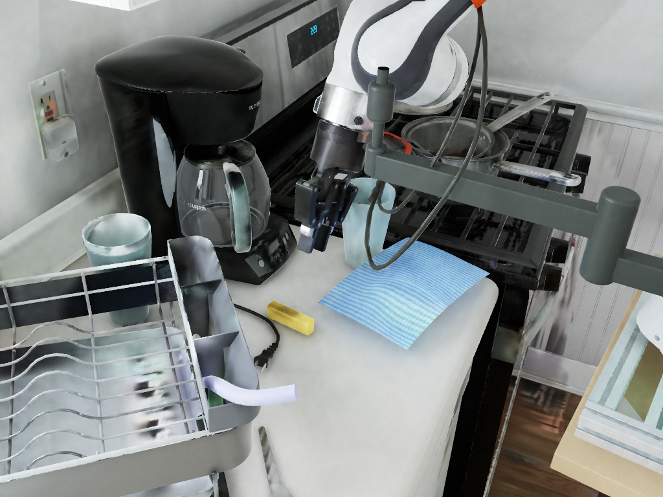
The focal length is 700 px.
Depth estimate for the dish rack seen at (144, 466), please. Answer in millimeters.
687
Depth estimate for the spot at (489, 200), please. Answer in millimeters.
710
Depth estimate for the cutlery caddy seen at (214, 299), please. Answer in millimeters.
844
Depth estimate for the black coffee maker seen at (190, 90), please. Answer in millimeters.
942
